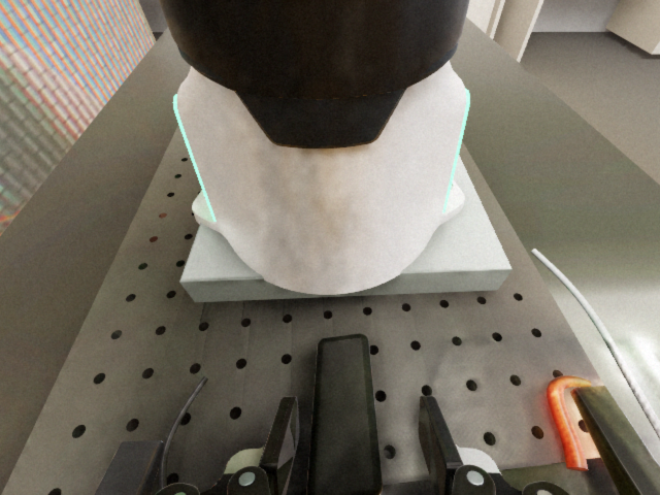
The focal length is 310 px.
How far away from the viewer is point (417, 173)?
0.484ft

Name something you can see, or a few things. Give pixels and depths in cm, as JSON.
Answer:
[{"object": "black rounded block", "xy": [343, 388], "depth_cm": 15.1}]

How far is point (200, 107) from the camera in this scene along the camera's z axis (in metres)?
0.139

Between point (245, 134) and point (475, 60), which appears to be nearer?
point (245, 134)

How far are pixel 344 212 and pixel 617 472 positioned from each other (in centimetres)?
16.8

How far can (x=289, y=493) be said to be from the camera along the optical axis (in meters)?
0.139

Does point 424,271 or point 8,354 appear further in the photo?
point 8,354

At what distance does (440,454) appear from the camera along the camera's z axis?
107 mm

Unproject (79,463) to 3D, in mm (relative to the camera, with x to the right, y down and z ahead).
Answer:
(-115, 100, 153)

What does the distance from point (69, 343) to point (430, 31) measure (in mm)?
264

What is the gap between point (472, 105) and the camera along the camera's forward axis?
396 mm

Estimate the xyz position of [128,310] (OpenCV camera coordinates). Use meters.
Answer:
(-0.124, 0.040, 0.203)

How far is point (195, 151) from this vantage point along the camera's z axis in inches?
6.43

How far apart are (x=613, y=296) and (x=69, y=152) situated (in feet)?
1.715

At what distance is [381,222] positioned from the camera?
0.152m

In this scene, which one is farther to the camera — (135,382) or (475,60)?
(475,60)

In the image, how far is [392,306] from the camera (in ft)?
0.639

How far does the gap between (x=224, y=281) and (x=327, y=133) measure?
0.365ft
